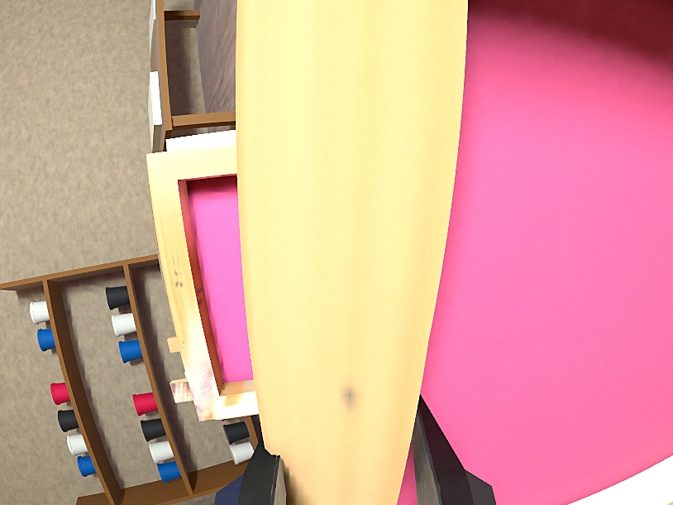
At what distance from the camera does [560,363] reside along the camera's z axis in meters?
0.116

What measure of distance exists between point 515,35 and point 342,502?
0.404 ft

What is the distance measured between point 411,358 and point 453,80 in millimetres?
47

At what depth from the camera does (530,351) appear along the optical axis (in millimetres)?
112

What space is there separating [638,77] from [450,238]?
78 mm

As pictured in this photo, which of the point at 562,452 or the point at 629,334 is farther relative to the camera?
the point at 562,452

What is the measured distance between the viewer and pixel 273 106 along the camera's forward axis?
0.051 metres

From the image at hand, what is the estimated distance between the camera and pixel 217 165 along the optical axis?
39.4 cm

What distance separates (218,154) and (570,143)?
368 mm

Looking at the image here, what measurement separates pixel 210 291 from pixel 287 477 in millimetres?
382

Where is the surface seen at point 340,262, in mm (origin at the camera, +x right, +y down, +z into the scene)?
(1, 2, 60)

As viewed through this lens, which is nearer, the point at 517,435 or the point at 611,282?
the point at 611,282

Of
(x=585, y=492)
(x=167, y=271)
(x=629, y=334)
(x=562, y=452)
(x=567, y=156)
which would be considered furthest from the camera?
(x=167, y=271)

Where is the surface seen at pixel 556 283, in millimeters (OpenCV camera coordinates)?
(66, 10, 103)

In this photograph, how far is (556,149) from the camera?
3.45 inches

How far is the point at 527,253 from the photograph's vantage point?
98 mm

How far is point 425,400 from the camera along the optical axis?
11.4 centimetres

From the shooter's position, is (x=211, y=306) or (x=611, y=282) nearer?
(x=611, y=282)

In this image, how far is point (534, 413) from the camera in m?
0.124

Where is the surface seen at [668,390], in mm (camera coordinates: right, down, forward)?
(169, 71, 137)

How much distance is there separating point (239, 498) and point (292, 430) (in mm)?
18

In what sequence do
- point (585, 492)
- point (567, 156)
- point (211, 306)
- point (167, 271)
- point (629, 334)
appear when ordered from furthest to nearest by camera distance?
point (211, 306), point (167, 271), point (585, 492), point (629, 334), point (567, 156)

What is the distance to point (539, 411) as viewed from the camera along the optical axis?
4.88 inches
